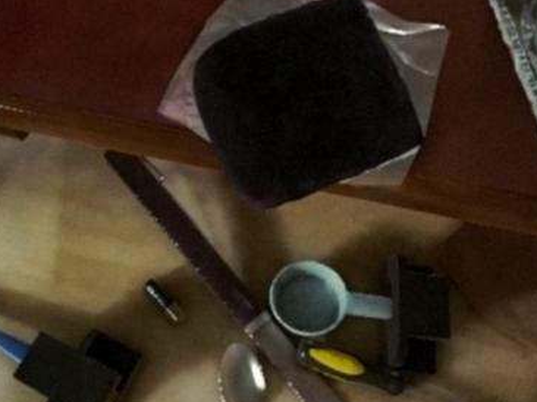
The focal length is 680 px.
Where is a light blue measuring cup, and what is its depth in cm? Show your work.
Position in the image: (310, 289)
Opposite edges: (284, 268), (450, 333)
Size in pixels = √((450 - 284)² + (333 - 268)²) = 178 px
True size ≈ 15.6 cm
Depth = focal length × true size / size in pixels = 680 × 15.6 / 178 = 59.6 cm
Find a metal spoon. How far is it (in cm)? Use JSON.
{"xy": [236, 364], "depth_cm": 63.0}
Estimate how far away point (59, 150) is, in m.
0.753
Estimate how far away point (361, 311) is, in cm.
62.2
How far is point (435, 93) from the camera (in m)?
0.572
